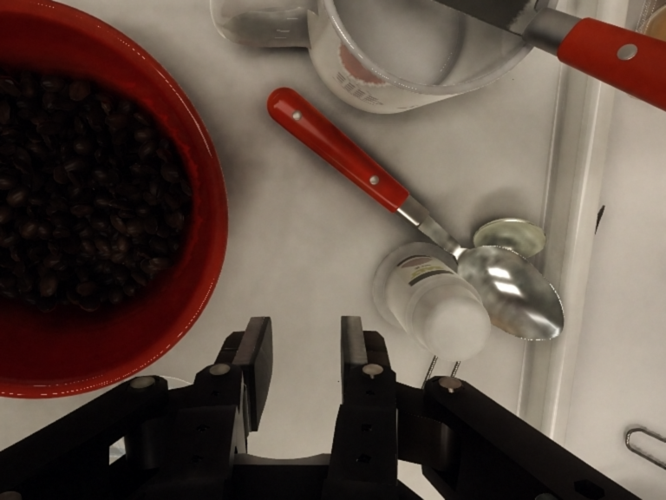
> The surface at x=427, y=444 vs the white bottle at x=425, y=301, which is nearer the lens?
The surface at x=427, y=444
> What's the camera depth reading for the spoon at x=485, y=268 (m)? Roughly is fine.
~0.28 metres
> What depth would a depth sensor at the camera report for the surface at x=226, y=326 (m)? Roughly is fine.
~0.27 metres
> What's the spatial distance between the surface at x=427, y=444 and the white bottle at x=425, y=301 (m)? Roughly is fine.
~0.10 metres
